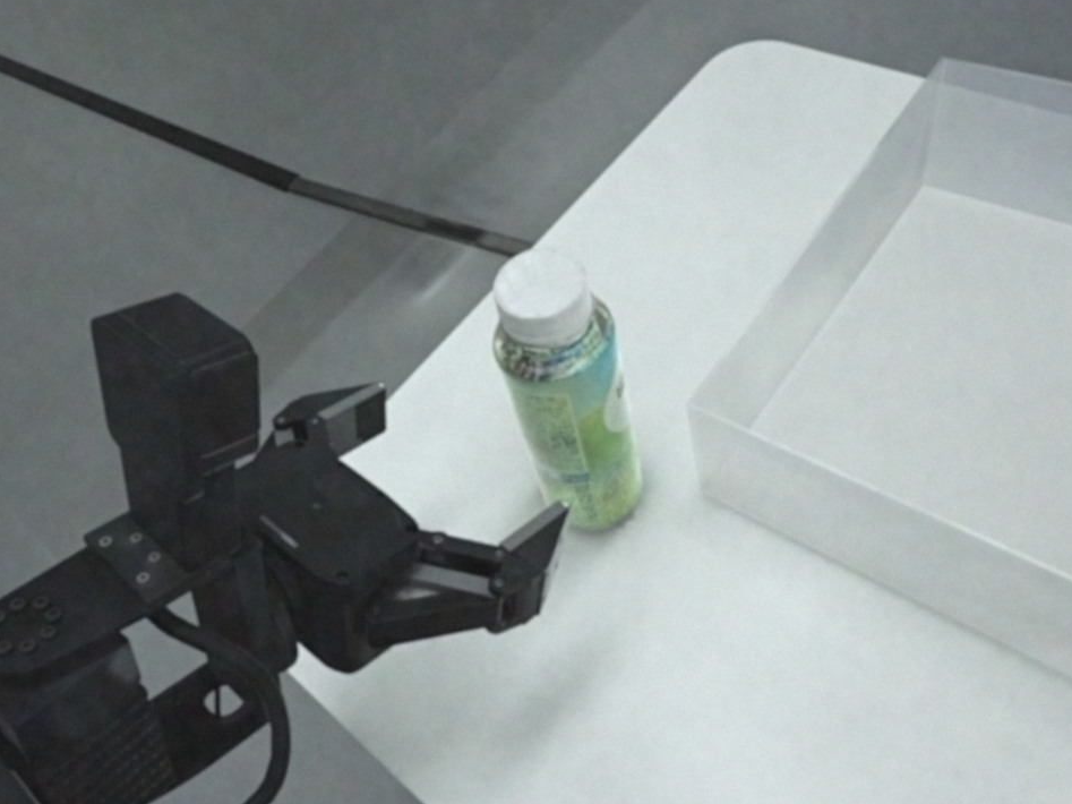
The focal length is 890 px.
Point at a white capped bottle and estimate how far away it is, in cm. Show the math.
Pixel: (593, 424)
Endpoints: (520, 432), (628, 400)
Size in the image = sqrt((628 - 520)**2 + (432 - 400)**2) = 113 px
Actual size ~ 5.4 cm
Depth = focal length * actual size / size in the image = 890 * 5.4 / 113 = 42.5 cm
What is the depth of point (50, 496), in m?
1.742
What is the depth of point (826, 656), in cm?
44.2
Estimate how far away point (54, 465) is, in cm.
178.0
